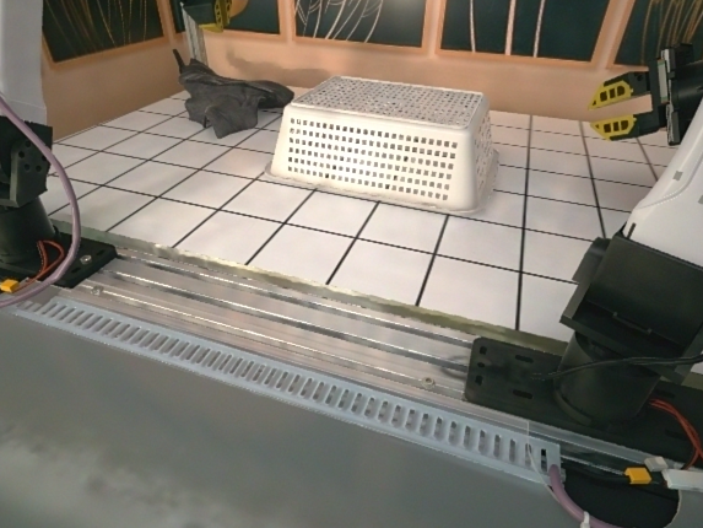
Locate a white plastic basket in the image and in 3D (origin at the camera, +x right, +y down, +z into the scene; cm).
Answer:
(466, 170), at (15.5, -12.6, 58.9)

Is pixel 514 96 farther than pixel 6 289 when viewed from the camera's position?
Yes

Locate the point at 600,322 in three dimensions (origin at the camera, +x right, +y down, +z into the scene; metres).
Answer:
(0.182, 0.042, 0.320)

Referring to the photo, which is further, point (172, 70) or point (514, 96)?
point (172, 70)

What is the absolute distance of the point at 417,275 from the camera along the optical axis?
49.5 centimetres

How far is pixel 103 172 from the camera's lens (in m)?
0.694

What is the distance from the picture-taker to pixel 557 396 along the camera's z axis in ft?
1.145

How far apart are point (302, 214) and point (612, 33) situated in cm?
74.0

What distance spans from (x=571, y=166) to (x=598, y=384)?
1.747 ft

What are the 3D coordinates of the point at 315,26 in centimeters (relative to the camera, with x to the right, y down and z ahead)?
(-8.4, -56.0, 103.4)

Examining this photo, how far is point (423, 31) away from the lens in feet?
3.161

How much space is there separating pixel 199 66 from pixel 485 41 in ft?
2.078

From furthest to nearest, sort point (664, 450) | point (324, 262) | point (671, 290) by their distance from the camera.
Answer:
point (324, 262)
point (664, 450)
point (671, 290)

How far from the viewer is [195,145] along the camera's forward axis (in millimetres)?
788

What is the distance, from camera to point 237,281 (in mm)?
483

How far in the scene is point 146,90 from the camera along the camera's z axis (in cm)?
104.5

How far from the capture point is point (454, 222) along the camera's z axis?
23.15 inches

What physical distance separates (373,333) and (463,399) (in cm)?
10.1
